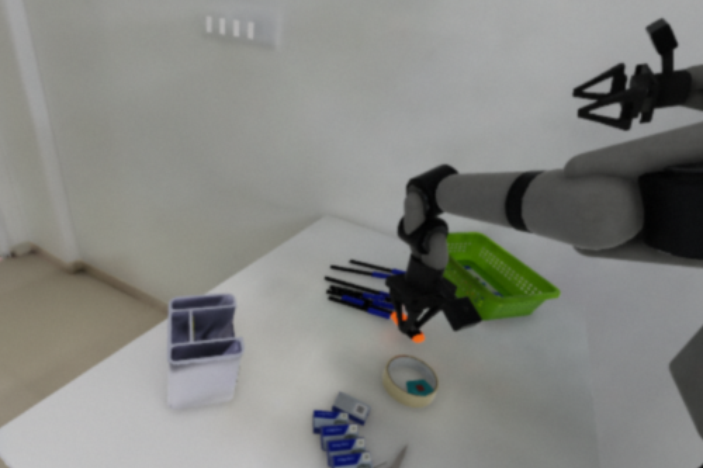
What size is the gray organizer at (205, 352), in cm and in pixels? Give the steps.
Real size ≈ 16.4 cm
Edges: (205, 295), (205, 404)
Size in the image = 404 − 295 = 109 px
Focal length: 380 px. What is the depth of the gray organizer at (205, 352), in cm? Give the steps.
Distance = focal length × real size / size in the image = 380 × 16.4 / 109 = 57.2 cm
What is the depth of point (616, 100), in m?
0.615
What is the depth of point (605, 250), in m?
0.333
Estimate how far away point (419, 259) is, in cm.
59.3
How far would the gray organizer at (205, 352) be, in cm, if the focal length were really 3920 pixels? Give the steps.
Distance = focal length × real size / size in the image = 3920 × 16.4 / 109 = 589.8 cm
